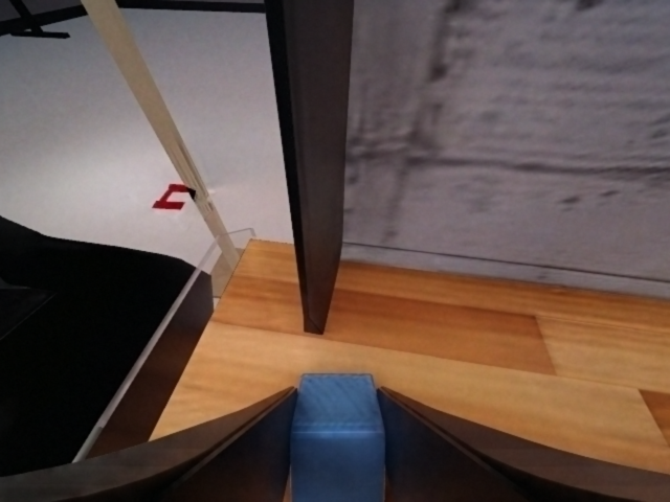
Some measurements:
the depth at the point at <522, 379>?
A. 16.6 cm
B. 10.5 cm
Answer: B.
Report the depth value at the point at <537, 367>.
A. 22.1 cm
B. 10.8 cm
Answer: B.
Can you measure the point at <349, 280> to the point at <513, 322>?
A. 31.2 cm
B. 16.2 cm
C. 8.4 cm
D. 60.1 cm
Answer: C.
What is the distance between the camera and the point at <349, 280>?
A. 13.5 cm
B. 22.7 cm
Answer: A.
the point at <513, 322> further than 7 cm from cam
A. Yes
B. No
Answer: A.
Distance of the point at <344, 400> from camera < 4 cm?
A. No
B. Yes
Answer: A.
